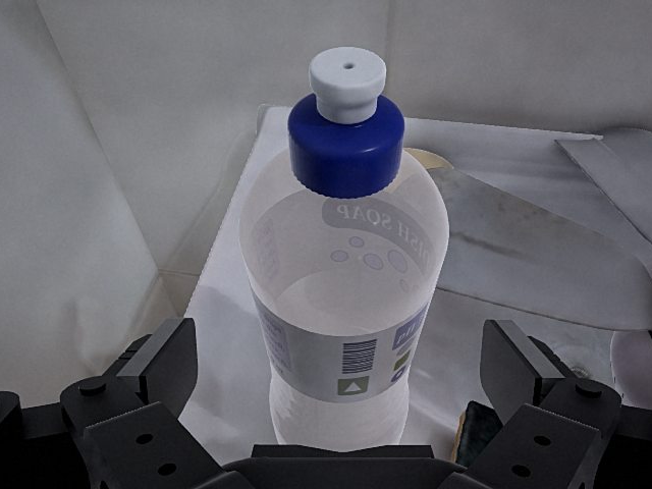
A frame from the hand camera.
Prompt: I need to know which is nearer the camera, the surface at <582, 449> or the bottle near <348, 323>.
Response: The surface at <582, 449>

Prompt: quick check: the surface at <229, 483> or the surface at <368, 128> closer to cam?
Response: The surface at <229, 483>

Prompt: Camera-to-surface at <566, 376> range?
Response: 11.4 centimetres

